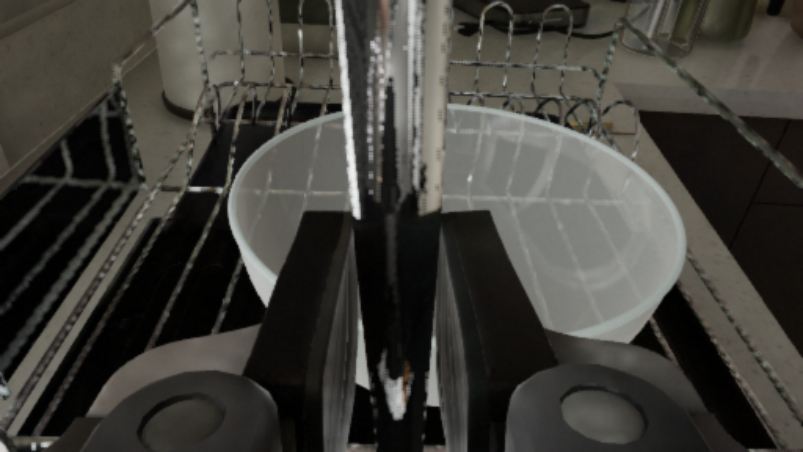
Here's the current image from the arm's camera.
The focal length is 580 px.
Which way, and how far, should the hand shift sideways to be centered on the dish rack at (165, 297)? Roughly is fine.
Left 0.12 metres
Tell me how far into the scene the dish rack at (165, 297) sits, measured from the camera. Roughly is fine.
Around 0.31 metres
